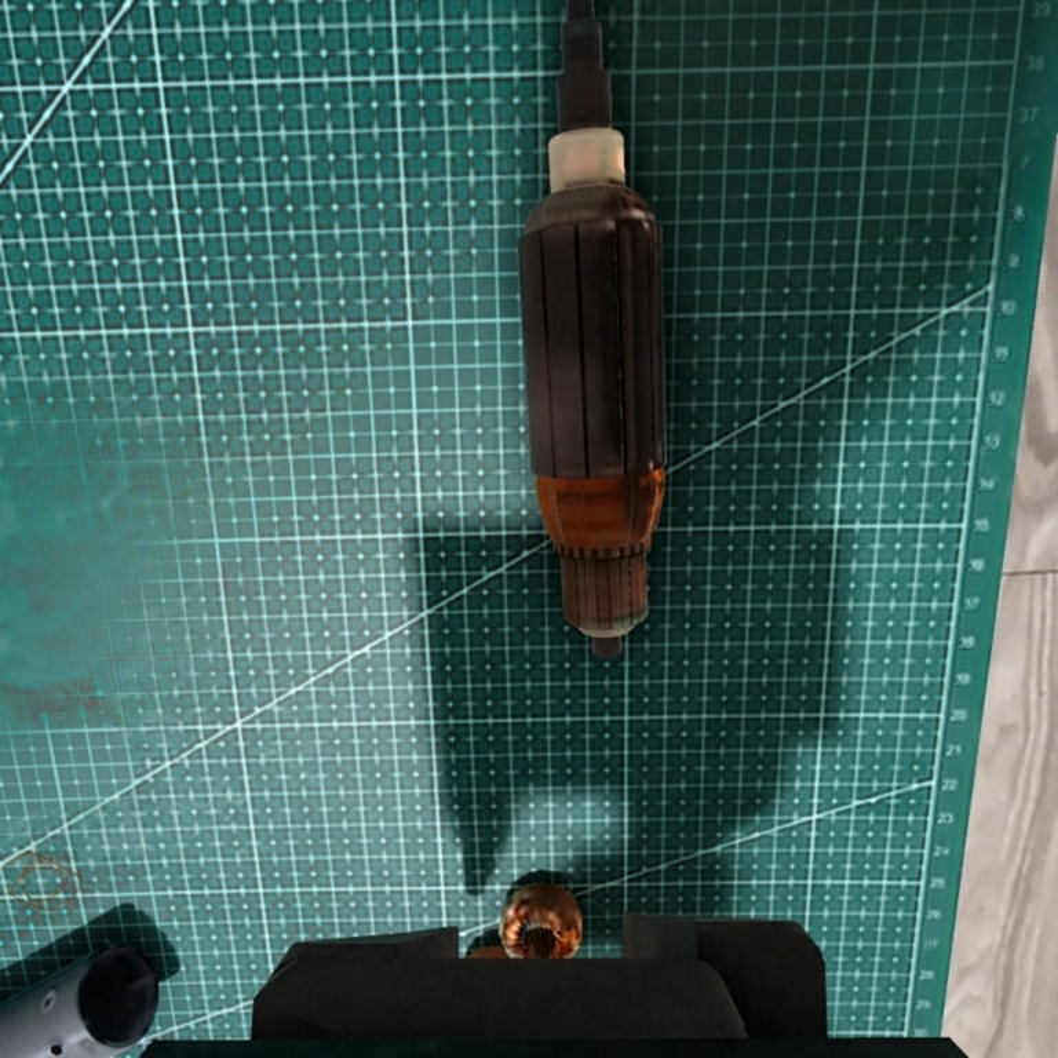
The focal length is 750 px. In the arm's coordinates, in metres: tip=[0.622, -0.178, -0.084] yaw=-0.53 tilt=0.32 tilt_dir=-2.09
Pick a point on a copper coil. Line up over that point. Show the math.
Copper coil: pixel (564, 909)
Spot straight below the gripper: (540, 926)
Offset right in the image ≈ 0.007 m
Offset up in the image ≈ 0.004 m
Image right, in the arm's axes = (cos(yaw), sin(yaw)) = (cos(-0.53), sin(-0.53)) = (0.863, -0.506)
Image up, in the arm's axes = (-sin(yaw), cos(yaw)) = (0.506, 0.863)
Move = offset right × image right + offset up × image up = 0.007 × (0.863, -0.506) + 0.004 × (0.506, 0.863) = (0.008, 0.000) m
New position = tip + move = (0.622, -0.178) + (0.008, 0.000) = (0.630, -0.178) m
Length of the move = √(0.008² + 0.000²) = 0.008 m
Lined up already (within 0.02 m)? 0.008 < 0.02, so yes
